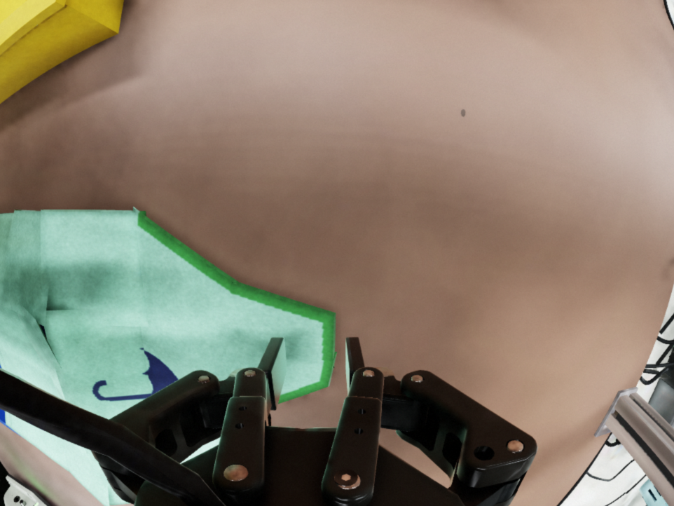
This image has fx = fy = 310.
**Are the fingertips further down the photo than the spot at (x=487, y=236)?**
yes

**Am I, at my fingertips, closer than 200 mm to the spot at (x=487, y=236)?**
yes

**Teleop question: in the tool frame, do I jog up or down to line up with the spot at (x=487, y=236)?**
up

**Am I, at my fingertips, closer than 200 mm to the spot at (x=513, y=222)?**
yes

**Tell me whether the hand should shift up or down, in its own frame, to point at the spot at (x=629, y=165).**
up

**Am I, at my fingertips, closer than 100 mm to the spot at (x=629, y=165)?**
no

